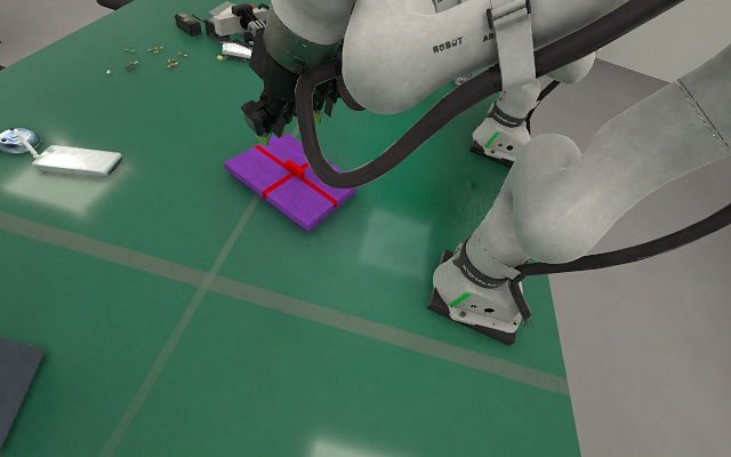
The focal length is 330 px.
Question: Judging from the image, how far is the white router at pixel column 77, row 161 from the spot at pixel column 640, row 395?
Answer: Around 237.5 cm.

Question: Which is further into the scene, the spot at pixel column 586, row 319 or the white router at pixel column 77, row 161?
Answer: The spot at pixel column 586, row 319.

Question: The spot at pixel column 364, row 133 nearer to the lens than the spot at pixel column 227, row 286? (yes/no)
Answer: No.

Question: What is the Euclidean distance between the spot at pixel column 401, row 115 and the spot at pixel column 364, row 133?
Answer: Around 20.5 cm.

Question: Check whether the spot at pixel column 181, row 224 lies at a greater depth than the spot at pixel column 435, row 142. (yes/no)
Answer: No.

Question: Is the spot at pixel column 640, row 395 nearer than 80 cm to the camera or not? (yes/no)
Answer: No.

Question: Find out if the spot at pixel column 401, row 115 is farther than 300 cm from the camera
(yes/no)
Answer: No.

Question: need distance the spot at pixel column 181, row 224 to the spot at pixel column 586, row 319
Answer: Around 200.6 cm.

